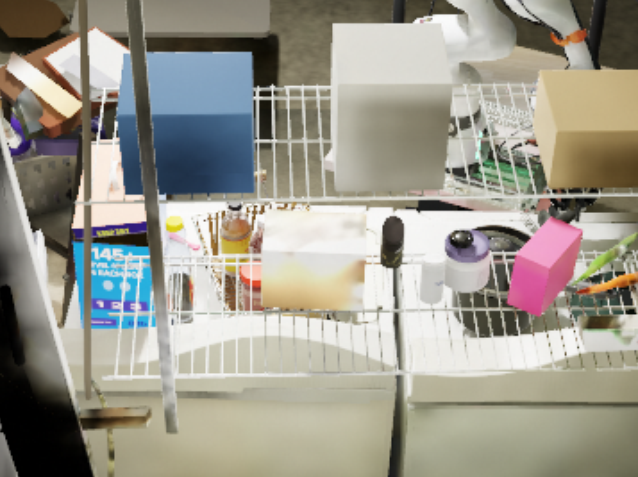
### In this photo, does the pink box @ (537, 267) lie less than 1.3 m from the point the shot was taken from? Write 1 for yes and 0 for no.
0

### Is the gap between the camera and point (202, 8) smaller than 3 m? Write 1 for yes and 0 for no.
0

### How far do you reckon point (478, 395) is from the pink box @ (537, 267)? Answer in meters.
0.42 m

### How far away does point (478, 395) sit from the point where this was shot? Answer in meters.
2.82 m

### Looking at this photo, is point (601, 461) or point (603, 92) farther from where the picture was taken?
point (601, 461)

